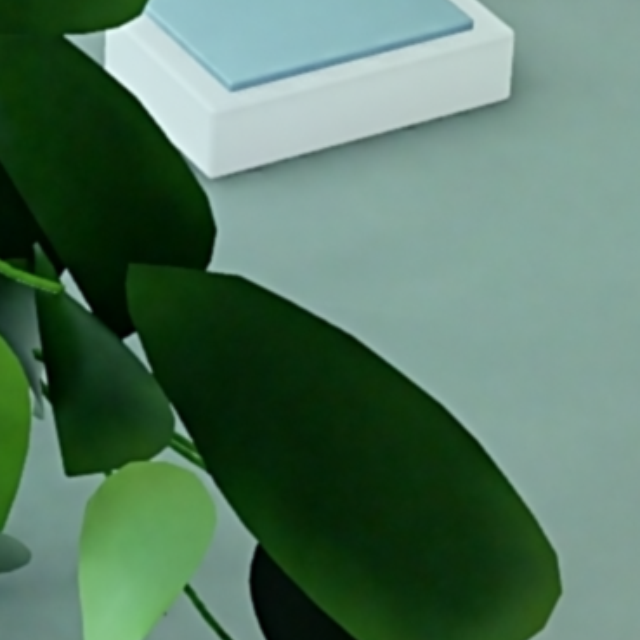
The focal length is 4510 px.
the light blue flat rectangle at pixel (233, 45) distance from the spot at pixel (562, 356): 15 cm
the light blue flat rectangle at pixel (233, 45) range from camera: 133 cm
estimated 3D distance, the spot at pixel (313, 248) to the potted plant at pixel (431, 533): 35 cm
